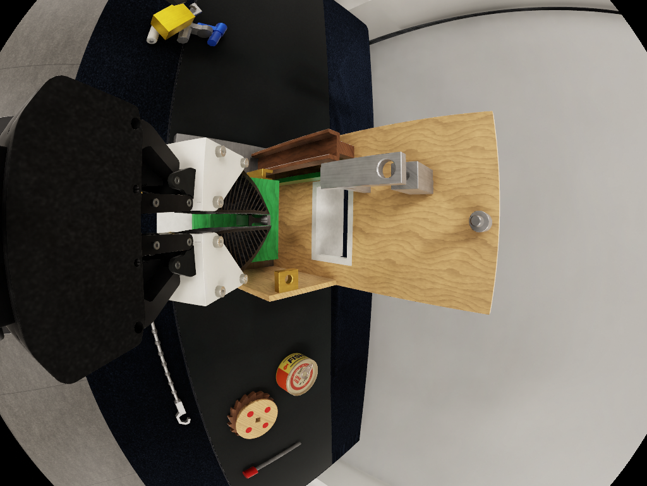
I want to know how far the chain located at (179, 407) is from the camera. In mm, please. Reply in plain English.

It's 270 mm away.

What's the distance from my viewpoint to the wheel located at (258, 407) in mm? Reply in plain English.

I'd estimate 354 mm.

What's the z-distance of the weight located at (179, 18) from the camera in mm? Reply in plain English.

About 196 mm from the camera.

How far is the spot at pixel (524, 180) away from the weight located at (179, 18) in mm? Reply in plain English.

Straight line: 665 mm.

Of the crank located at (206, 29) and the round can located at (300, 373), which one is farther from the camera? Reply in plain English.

The round can, it's more distant.

